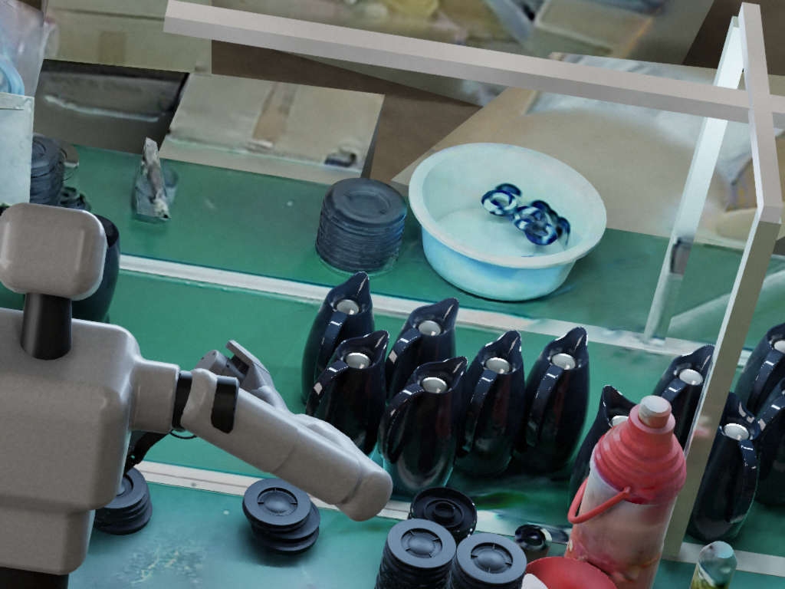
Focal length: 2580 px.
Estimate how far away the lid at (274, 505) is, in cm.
428.7
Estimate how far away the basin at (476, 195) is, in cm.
502.3
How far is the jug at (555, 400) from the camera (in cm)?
463.3
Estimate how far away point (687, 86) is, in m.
4.184
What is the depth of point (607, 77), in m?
4.169
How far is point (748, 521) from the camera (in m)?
4.488
